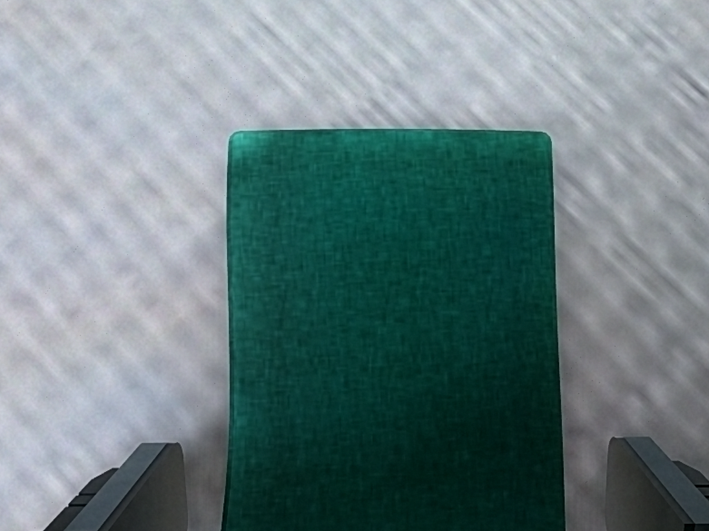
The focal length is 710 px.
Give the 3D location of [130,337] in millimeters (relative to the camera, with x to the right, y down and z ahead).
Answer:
(-53, 17, 171)

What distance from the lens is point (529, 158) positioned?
143 millimetres

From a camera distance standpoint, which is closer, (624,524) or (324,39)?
(624,524)

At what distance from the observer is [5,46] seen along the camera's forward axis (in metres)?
0.19

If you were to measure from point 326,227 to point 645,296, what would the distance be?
0.08m

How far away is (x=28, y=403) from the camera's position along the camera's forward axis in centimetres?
16.9

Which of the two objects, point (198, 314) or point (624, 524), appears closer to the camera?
point (624, 524)

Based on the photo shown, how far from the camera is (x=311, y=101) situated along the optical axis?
183mm

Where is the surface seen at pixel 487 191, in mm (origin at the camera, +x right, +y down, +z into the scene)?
(27, -15, 142)

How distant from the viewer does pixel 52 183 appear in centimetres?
18.1

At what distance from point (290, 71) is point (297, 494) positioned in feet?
0.35

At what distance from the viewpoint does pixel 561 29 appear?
18.4cm

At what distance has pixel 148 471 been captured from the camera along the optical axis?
125mm

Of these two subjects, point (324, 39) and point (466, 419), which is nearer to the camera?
point (466, 419)

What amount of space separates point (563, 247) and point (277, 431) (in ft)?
0.27

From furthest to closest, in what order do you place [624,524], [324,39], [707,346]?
[324,39] > [707,346] > [624,524]

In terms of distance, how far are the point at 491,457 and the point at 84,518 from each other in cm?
7.0

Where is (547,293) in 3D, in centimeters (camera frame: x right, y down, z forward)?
(3.8, 0.6, 13.6)

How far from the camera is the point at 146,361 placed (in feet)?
0.56

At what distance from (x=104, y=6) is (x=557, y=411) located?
151 millimetres

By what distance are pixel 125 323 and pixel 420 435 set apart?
8.0cm

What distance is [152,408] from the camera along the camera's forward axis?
16.7cm

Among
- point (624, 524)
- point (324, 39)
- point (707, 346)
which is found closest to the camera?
point (624, 524)
